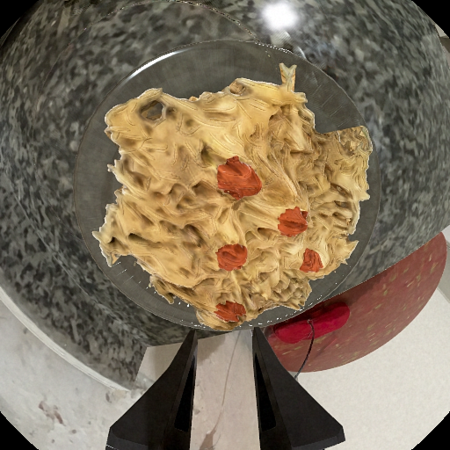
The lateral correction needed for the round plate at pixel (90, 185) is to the left.
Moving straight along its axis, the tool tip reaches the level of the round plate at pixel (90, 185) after 4.4 cm.
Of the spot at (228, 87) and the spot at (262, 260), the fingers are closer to the spot at (262, 260).
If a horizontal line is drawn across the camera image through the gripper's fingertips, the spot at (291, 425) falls below it.
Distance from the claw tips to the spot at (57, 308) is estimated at 19.2 cm.
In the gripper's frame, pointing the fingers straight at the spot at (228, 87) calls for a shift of 0.2 cm to the right and 13.0 cm up.
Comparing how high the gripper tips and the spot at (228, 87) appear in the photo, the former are lower.
